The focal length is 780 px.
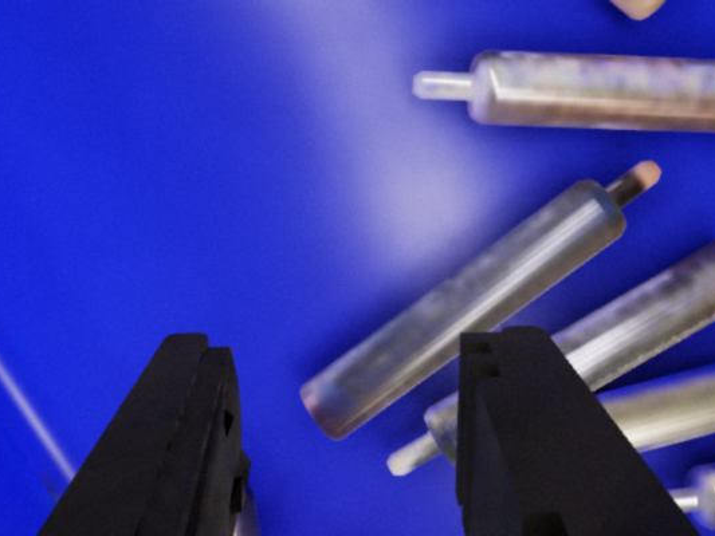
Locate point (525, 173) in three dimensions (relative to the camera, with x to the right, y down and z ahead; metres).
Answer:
(0.027, -0.015, 0.124)

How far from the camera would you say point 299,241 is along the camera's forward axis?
12.3cm

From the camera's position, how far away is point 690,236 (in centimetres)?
12.8

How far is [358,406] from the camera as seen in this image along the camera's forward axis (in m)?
0.119

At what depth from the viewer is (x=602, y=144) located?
0.124m

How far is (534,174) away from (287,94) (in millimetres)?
41

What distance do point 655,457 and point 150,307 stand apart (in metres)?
0.090

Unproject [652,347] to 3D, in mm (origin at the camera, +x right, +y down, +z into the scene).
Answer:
(46, 12, 121)

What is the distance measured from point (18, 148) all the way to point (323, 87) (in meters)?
0.047

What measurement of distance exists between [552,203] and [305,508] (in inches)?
2.59

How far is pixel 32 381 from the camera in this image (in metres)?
0.125

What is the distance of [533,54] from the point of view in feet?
0.368

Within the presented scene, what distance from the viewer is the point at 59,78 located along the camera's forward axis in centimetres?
11.5

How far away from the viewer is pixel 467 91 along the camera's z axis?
0.371 feet
